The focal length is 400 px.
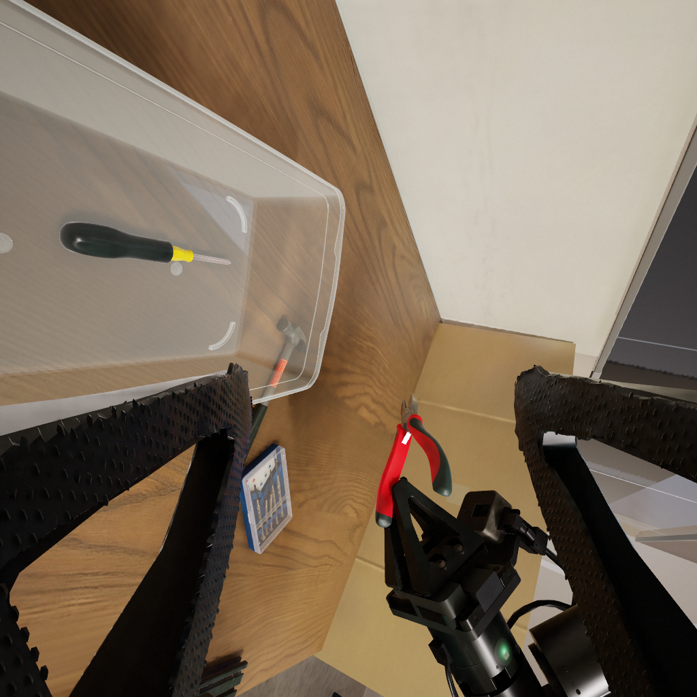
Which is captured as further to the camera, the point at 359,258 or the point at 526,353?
the point at 526,353

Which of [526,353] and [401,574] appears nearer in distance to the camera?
[401,574]

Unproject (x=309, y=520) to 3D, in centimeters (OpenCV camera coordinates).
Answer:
(-6.4, 28.3, 66.1)

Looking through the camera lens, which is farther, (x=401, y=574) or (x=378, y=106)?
(x=378, y=106)

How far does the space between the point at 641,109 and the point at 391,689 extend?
99.7 cm

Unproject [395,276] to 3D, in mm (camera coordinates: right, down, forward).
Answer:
(89, -134, 753)

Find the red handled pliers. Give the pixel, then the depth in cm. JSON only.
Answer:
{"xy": [414, 430], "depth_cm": 32.0}

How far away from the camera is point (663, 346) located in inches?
34.04

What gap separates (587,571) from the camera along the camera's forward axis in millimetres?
64

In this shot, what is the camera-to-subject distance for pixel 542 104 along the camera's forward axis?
0.463 m

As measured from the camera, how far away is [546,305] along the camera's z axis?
82.8 centimetres

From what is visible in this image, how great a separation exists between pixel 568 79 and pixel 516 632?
88.3cm

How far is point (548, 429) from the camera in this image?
0.074 metres

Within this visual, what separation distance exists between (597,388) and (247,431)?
0.213 ft

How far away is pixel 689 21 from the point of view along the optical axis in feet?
1.152

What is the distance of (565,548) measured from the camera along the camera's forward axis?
0.228 feet

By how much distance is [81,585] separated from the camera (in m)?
0.332

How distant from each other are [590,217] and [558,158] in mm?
117
